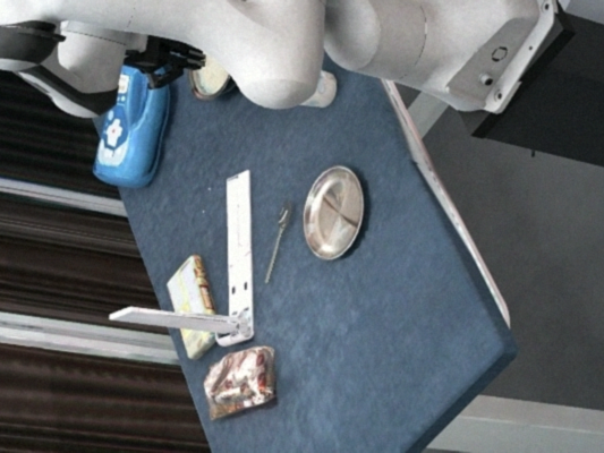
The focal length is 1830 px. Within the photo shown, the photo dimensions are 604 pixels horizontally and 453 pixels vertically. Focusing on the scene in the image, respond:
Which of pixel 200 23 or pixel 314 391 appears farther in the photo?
pixel 314 391

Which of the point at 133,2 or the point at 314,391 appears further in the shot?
the point at 314,391

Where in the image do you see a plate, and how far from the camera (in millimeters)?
[341,206], 2677 millimeters

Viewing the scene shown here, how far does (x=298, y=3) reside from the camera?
7.271 feet

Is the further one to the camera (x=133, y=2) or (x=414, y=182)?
(x=414, y=182)

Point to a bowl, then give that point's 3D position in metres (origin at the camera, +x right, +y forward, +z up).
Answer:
(194, 80), at (-0.175, 2.976, 0.236)

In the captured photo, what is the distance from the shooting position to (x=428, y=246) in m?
2.512

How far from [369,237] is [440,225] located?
5.77 inches

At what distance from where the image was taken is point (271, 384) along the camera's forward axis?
2730mm

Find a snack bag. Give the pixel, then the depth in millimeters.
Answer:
(228, 378), 2768 millimeters

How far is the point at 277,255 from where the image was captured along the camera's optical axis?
2786 mm

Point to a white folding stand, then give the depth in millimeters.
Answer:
[178,319], 2739 millimeters

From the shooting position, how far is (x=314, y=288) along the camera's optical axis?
2.700 m

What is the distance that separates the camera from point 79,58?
2586 millimetres

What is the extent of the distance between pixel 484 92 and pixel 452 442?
585mm

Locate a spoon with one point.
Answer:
(287, 218)

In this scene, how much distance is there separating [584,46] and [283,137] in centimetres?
52.5

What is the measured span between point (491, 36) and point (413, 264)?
35.8cm

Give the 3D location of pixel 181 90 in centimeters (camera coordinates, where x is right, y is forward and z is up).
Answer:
(-20.1, 306.9, 22.9)

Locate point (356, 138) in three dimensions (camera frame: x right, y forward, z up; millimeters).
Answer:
(79, 2675, 128)

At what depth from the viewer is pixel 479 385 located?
7.941ft

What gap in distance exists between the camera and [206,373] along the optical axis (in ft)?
9.471
